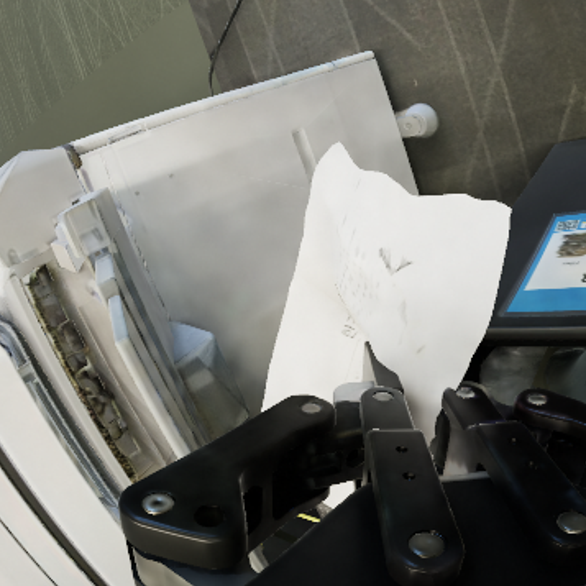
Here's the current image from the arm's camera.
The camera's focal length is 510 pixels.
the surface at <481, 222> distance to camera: 13.6 centimeters
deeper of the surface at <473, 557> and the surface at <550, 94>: The surface at <550, 94>
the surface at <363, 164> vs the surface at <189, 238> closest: The surface at <189, 238>
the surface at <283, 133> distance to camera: 81.3 centimeters
